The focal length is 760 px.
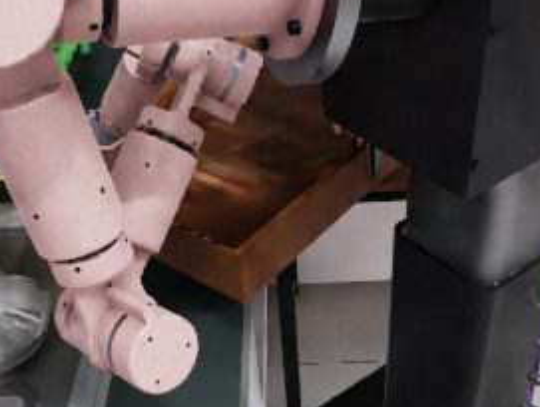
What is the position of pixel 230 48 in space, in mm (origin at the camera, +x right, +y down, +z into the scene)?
(-37, -137, 696)

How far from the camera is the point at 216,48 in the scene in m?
0.68

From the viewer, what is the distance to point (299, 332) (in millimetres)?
1932

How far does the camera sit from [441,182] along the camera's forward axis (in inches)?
24.29

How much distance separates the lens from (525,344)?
85.9 centimetres

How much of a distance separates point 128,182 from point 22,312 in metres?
0.62

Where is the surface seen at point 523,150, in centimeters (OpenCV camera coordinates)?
(20.0, -4.1, 61.7)

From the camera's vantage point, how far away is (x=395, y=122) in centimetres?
63.5

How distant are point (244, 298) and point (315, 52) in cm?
39.0

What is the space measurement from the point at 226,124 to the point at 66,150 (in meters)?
0.62

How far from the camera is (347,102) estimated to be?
679mm

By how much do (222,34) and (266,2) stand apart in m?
0.04

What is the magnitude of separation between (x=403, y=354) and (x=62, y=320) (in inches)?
17.51

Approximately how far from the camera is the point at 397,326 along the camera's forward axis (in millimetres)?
905

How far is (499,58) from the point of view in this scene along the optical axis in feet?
1.77

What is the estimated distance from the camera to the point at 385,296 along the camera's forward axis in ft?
6.62

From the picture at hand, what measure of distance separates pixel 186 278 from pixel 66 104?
492 mm

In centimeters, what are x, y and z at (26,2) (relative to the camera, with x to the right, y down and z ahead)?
(-12.8, -10.4, 40.4)
